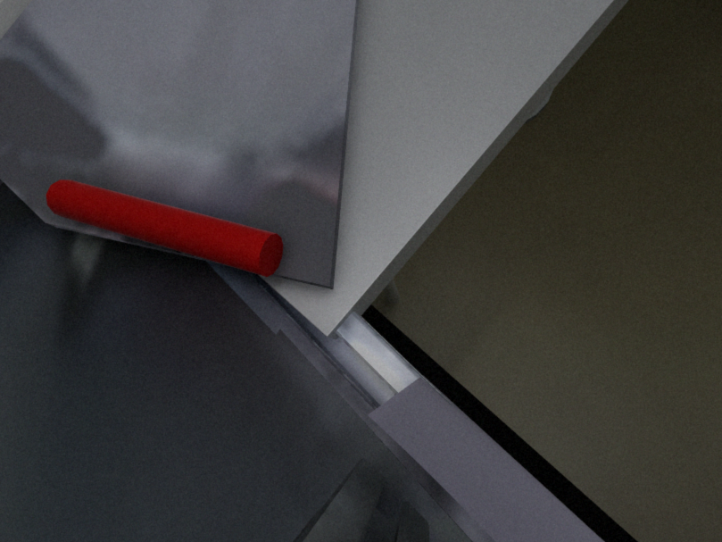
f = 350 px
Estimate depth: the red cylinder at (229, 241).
12.1 cm
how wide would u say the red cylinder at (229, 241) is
1.6 cm
